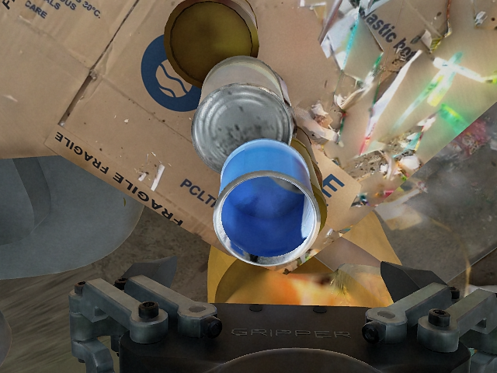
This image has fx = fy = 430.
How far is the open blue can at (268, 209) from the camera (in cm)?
31.7
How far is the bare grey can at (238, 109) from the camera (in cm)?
33.2
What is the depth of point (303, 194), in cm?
33.7
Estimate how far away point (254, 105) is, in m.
0.31
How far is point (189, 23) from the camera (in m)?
0.38
